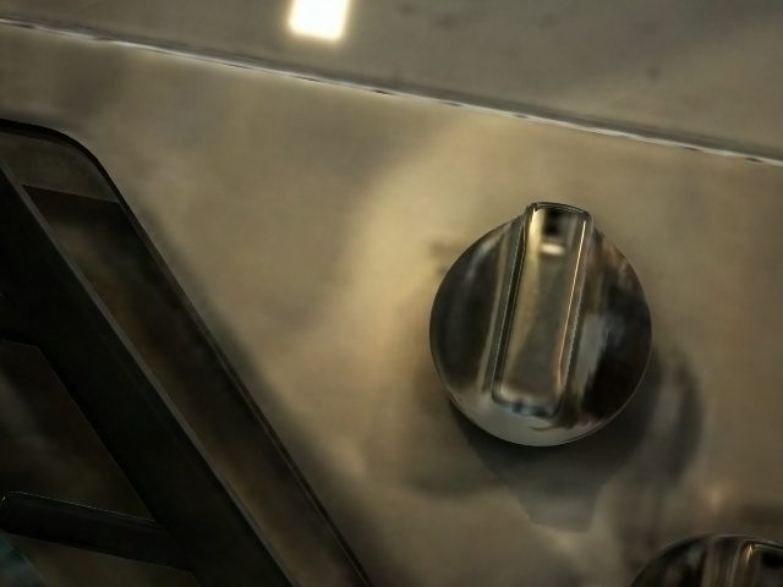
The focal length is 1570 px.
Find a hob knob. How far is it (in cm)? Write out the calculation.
Position in the image: (574, 318)
Edges: (473, 242), (608, 423)
Size in pixels = √((608 - 473)² + (423 - 242)²) = 226 px
Actual size ≈ 4.4 cm
Depth = focal length · actual size / size in pixels = 1570 · 4.4 / 226 = 30.6 cm
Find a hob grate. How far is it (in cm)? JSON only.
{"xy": [186, 476], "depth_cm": 29.0}
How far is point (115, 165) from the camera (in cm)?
34.4
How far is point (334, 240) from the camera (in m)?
0.338
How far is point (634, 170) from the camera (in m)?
0.335
